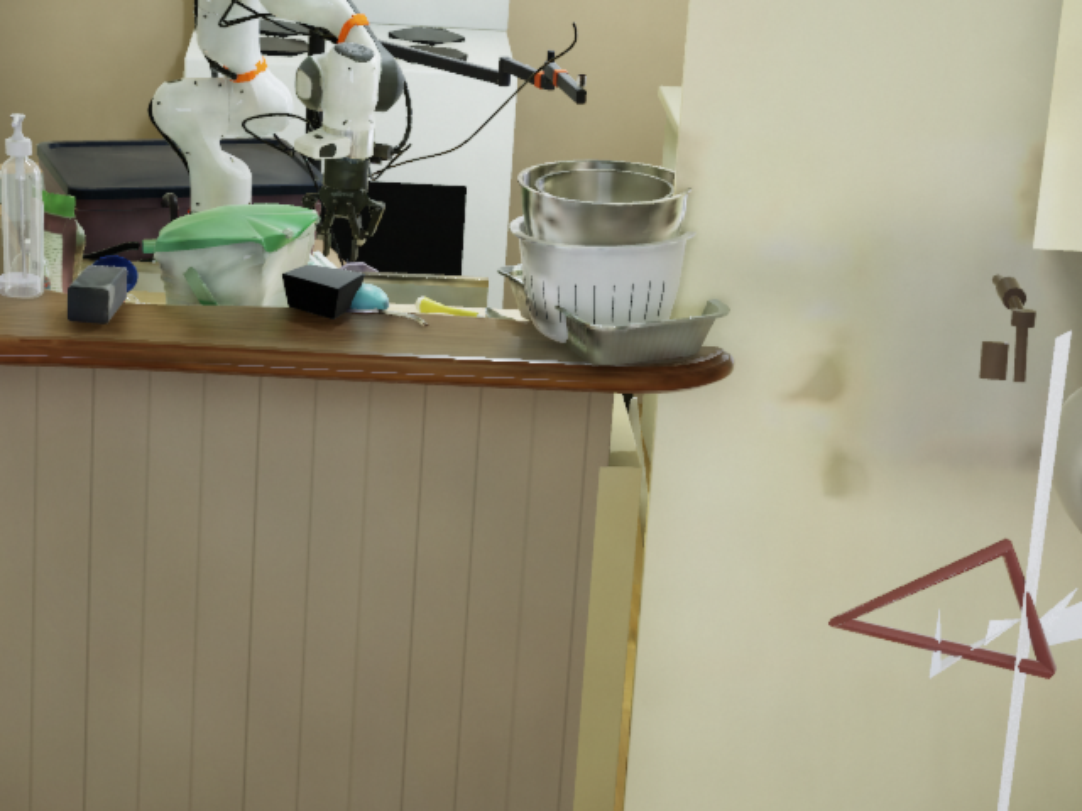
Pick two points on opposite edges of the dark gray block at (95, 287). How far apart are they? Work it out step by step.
Actual size ≈ 7.2 cm
Edge pixels: (79, 275), (119, 305)
Apparent size = √((119 - 79)² + (305 - 275)²) = 50 px
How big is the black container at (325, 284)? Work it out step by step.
Actual size ≈ 15.6 cm
Edge pixels: (284, 285), (388, 302)
Apparent size = √((388 - 284)² + (302 - 285)²) = 105 px
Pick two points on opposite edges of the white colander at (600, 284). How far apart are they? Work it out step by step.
Actual size ≈ 22.5 cm
Edge pixels: (522, 277), (677, 291)
Apparent size = √((677 - 522)² + (291 - 277)²) = 156 px
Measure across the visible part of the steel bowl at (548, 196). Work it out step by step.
Actual size ≈ 23.2 cm
Edge pixels: (522, 203), (685, 203)
Apparent size = 685 - 522 = 163 px
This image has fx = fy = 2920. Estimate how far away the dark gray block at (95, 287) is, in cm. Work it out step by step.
Depth = focal length · actual size / apparent size = 2920 · 7.2 / 50 = 420.5 cm
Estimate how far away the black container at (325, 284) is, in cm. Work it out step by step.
Depth = focal length · actual size / apparent size = 2920 · 15.6 / 105 = 433.8 cm
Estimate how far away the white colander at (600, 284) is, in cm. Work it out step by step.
Depth = focal length · actual size / apparent size = 2920 · 22.5 / 156 = 421.2 cm
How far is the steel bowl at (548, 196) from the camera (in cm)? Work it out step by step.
Depth = focal length · actual size / apparent size = 2920 · 23.2 / 163 = 415.6 cm
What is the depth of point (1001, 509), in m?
4.36
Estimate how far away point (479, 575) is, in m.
4.29
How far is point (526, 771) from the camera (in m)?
4.39
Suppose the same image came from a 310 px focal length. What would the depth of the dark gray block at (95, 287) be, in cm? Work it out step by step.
Depth = focal length · actual size / apparent size = 310 · 7.2 / 50 = 44.6 cm
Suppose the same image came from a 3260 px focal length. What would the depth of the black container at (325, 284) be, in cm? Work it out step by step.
Depth = focal length · actual size / apparent size = 3260 · 15.6 / 105 = 484.3 cm
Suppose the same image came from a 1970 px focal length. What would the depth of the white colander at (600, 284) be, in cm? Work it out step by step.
Depth = focal length · actual size / apparent size = 1970 · 22.5 / 156 = 284.1 cm
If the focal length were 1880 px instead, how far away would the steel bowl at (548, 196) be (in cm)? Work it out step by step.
Depth = focal length · actual size / apparent size = 1880 · 23.2 / 163 = 267.6 cm
